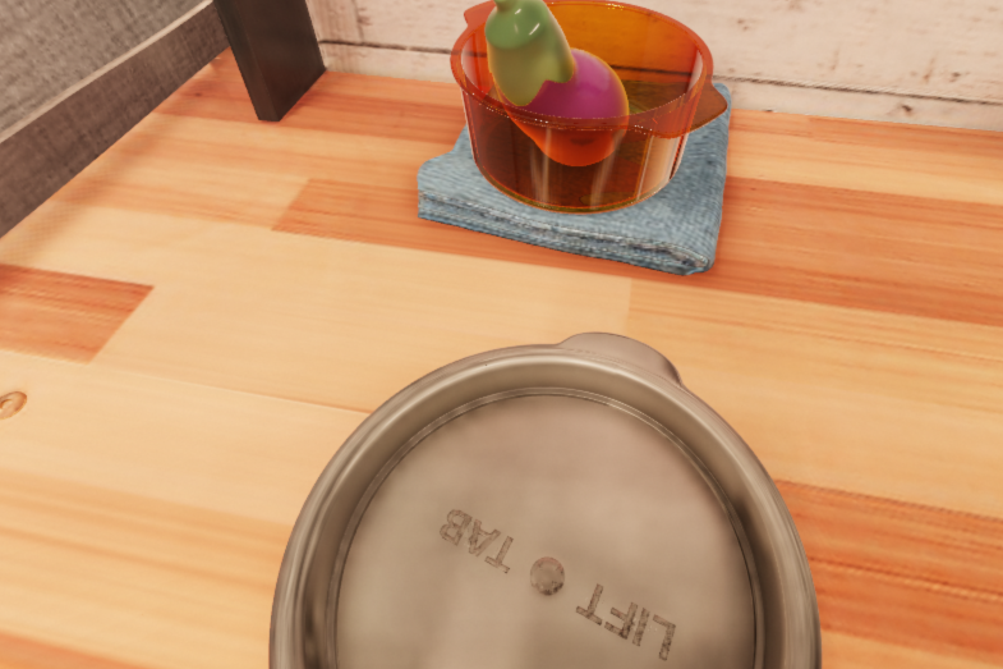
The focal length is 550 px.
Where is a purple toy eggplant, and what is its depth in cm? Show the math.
Location: (569, 85)
Opposite edges: (509, 105), (568, 45)
Apparent span = sqrt((568 - 509)**2 + (105 - 45)**2) = 84 px
Actual span ~ 2.3 cm
Distance from the camera = focal length * actual span / apparent span = 550 * 2.3 / 84 = 15.1 cm
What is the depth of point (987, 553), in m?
0.123
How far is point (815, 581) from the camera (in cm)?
11.9
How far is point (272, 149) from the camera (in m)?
0.223
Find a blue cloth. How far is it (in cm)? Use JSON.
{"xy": [667, 227], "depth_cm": 17.7}
